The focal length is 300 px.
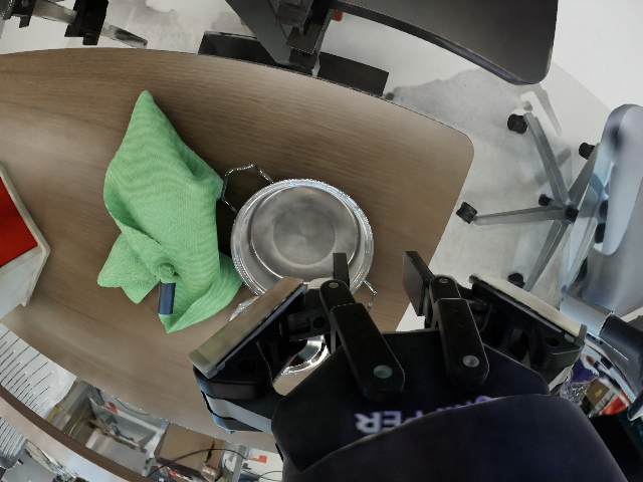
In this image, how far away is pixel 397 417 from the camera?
0.063 meters

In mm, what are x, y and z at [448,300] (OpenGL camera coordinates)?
(46, -22, -100)

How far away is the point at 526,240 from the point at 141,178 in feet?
3.984

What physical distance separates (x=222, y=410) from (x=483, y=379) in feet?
0.252

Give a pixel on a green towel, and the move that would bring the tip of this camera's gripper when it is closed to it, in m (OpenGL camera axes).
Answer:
(177, 251), offset (-0.132, 0.008, -0.020)

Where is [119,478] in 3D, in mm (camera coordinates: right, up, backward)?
(-225, -264, -198)

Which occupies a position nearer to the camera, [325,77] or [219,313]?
[219,313]

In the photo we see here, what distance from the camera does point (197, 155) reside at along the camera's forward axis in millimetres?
203

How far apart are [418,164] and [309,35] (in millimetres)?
127

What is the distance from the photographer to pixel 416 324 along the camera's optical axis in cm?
108.9

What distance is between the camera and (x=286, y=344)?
0.121 m

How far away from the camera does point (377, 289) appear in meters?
0.245

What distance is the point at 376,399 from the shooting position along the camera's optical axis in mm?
67

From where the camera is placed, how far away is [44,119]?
189 mm

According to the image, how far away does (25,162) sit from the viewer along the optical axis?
0.668ft

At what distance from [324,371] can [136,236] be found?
0.181 meters

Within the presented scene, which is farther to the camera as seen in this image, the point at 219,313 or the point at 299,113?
the point at 219,313
